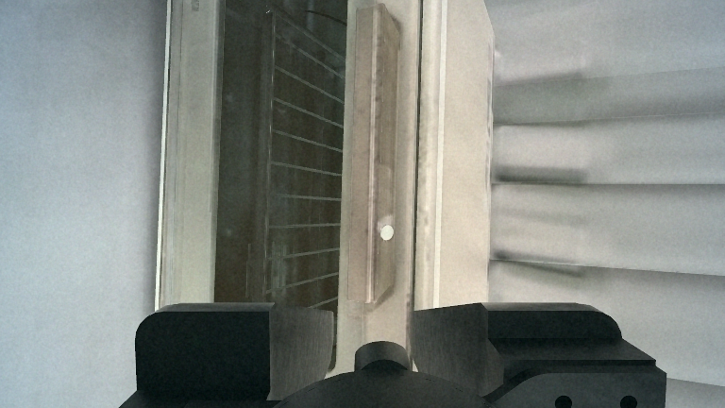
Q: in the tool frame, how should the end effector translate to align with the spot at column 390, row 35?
Right 0.9 cm, up 12.0 cm.

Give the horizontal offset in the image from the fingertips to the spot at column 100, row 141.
Left 16.6 cm.

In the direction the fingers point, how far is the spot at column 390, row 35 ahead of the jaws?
3.4 cm.

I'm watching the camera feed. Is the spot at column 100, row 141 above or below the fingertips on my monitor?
Above.

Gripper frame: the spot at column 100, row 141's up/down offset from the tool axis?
Up 7.8 cm.

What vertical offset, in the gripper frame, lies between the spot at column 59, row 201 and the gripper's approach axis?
Up 4.2 cm.

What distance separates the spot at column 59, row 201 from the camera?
24.4 cm.

